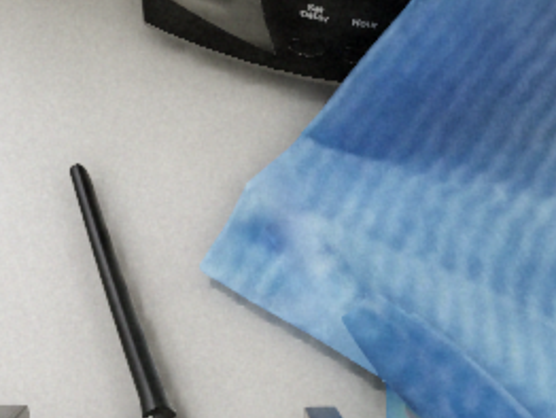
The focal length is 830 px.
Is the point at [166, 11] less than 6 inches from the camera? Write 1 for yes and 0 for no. 0
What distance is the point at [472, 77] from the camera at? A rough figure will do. Approximately 9 inches
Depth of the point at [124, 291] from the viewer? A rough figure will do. Approximately 8 inches
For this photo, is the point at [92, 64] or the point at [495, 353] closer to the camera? The point at [495, 353]
